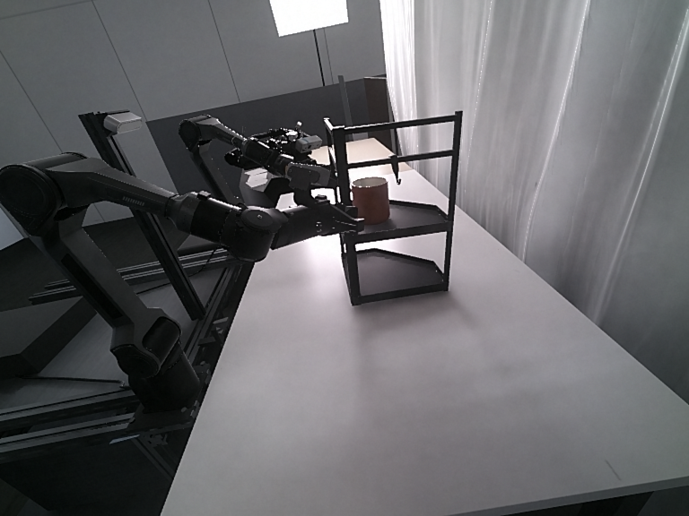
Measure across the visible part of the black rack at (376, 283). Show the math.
True size ~ 37.2 cm
Edges: (393, 121), (404, 296)
Size in pixels = sqrt((404 - 393)**2 + (296 - 121)**2) = 175 px
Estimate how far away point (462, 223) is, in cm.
100.4
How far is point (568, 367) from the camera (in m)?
0.498
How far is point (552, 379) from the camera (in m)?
0.486
